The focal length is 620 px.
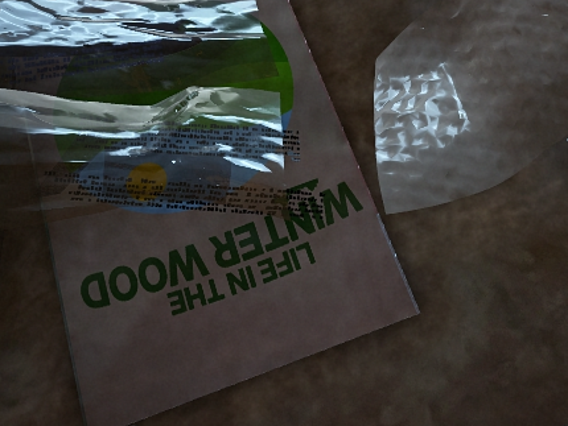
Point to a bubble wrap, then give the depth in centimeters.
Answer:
(543, 21), 26.1 centimeters

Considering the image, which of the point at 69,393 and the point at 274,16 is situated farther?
the point at 274,16

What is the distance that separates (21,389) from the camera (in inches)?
11.62

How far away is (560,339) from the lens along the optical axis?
266 mm

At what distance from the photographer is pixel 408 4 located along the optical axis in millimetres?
332

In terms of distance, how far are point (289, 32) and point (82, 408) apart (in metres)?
0.21

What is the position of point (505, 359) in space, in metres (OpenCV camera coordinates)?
(0.096, 0.064, 0.267)

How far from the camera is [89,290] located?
0.991 ft

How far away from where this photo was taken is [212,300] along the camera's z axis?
0.29 metres

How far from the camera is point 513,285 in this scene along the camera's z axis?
276 mm

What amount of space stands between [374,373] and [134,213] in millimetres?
138

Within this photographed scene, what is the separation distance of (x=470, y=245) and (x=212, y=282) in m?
0.12

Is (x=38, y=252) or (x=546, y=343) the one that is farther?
(x=38, y=252)

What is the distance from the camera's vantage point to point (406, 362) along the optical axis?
0.27 metres

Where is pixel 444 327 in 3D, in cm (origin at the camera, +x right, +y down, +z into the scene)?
(7.2, 5.1, 27.5)

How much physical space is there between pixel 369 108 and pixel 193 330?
0.453ft

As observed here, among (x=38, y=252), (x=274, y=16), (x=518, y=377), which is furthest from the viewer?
(x=274, y=16)

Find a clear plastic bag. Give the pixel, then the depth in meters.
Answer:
[165, 37], 0.278 meters

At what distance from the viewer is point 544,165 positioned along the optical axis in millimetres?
291
